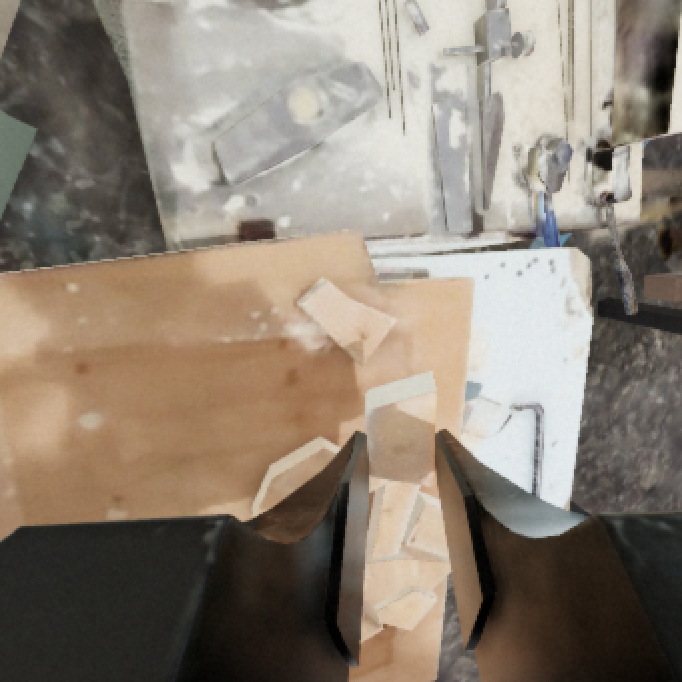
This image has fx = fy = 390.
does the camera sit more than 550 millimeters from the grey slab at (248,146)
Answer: no
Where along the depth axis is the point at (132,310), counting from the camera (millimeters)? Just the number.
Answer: 179
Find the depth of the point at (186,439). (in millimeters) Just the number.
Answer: 199
